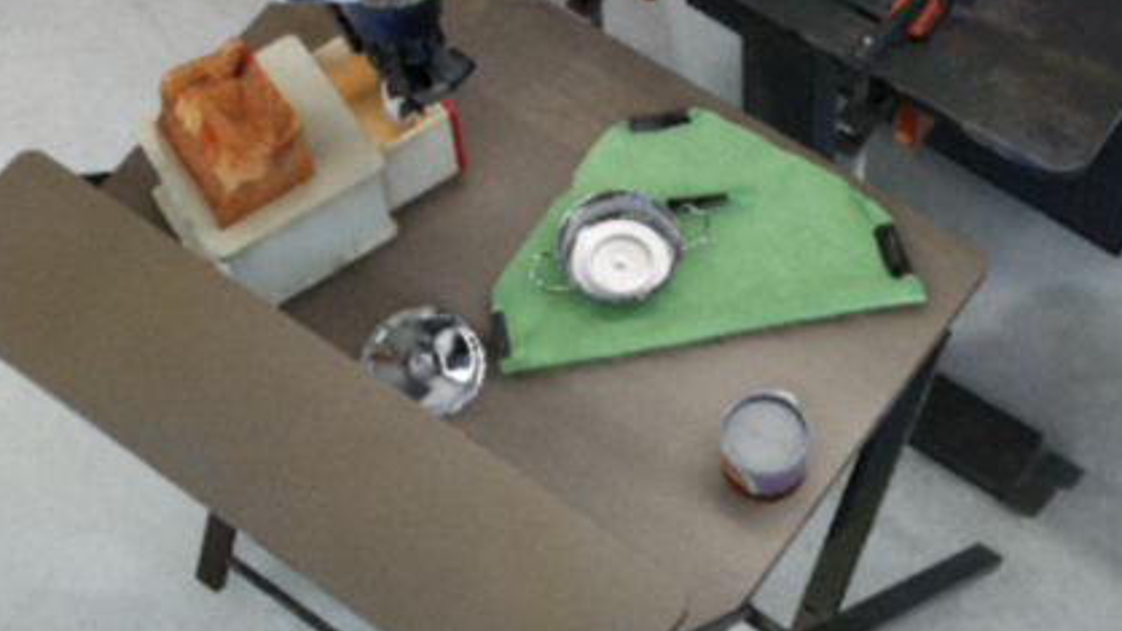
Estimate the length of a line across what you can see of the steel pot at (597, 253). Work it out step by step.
Physical size ≈ 9.8 cm
Edges: (604, 308), (635, 191)
Size in pixels = sqrt((635 - 604)^2 + (308 - 191)^2) = 121 px
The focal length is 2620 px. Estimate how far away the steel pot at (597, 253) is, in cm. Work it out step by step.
Depth = focal length * physical size / size in pixels = 2620 * 9.8 / 121 = 212.2 cm
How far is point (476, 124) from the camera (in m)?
2.149
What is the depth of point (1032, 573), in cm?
262.9
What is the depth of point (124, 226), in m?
1.982
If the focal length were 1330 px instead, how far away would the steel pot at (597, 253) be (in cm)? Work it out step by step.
Depth = focal length * physical size / size in pixels = 1330 * 9.8 / 121 = 107.7 cm
